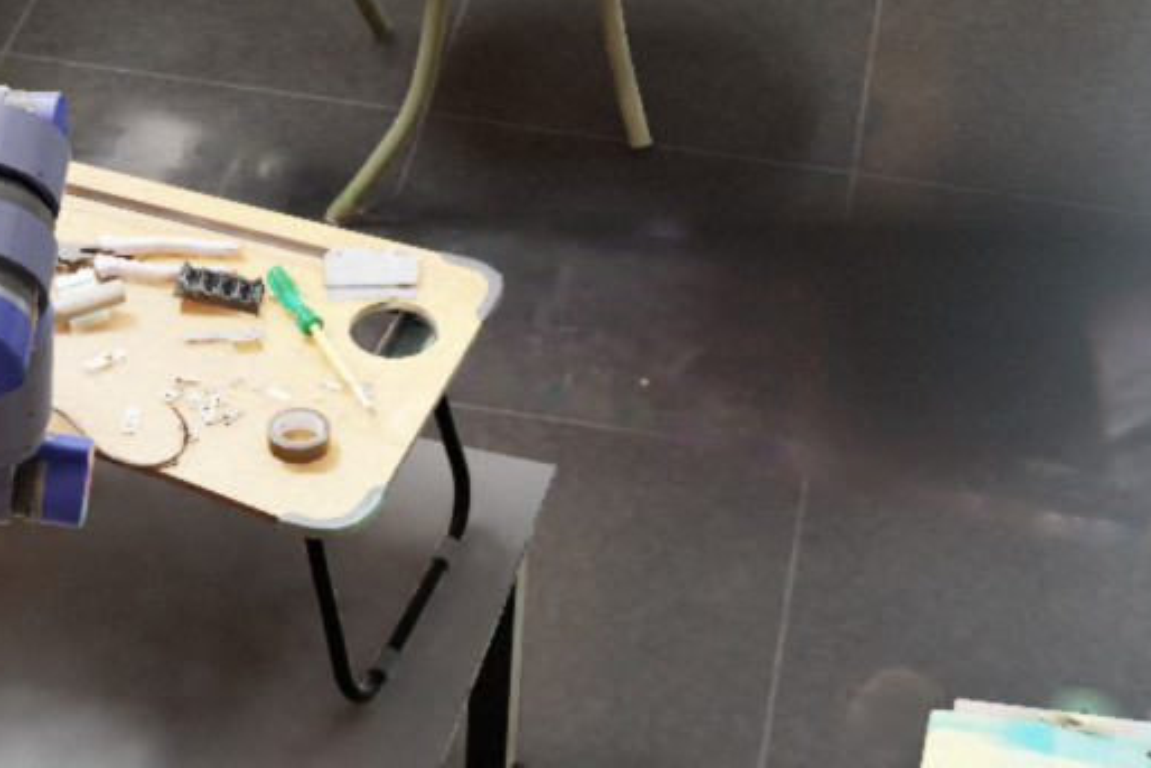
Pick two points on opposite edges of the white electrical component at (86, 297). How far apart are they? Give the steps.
True size ≈ 6.0 cm
Edge pixels: (56, 297), (124, 297)
Apparent size = 124 - 56 = 68 px
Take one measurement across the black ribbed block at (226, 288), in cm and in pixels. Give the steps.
True size ≈ 8.0 cm
Edge pixels: (176, 278), (264, 297)
Apparent size = sqrt((264 - 176)^2 + (297 - 278)^2) = 90 px
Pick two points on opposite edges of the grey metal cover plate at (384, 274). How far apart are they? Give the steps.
True size ≈ 8.6 cm
Edge pixels: (325, 273), (418, 273)
Apparent size = 418 - 325 = 93 px
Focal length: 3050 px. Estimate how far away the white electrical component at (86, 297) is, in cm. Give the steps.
Distance from the camera = focal length * true size / apparent size = 3050 * 6.0 / 68 = 269.1 cm
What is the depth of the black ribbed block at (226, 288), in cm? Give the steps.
Distance from the camera = focal length * true size / apparent size = 3050 * 8.0 / 90 = 271.1 cm
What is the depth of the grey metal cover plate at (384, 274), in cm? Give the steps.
Distance from the camera = focal length * true size / apparent size = 3050 * 8.6 / 93 = 282.0 cm
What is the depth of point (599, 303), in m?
3.94
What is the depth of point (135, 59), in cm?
427.9
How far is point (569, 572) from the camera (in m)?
3.55
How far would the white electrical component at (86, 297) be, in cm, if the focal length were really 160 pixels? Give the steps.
Distance from the camera = focal length * true size / apparent size = 160 * 6.0 / 68 = 14.1 cm
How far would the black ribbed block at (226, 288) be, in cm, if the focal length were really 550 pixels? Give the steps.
Distance from the camera = focal length * true size / apparent size = 550 * 8.0 / 90 = 48.9 cm
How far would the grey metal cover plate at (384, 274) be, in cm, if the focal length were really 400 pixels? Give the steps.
Distance from the camera = focal length * true size / apparent size = 400 * 8.6 / 93 = 37.0 cm
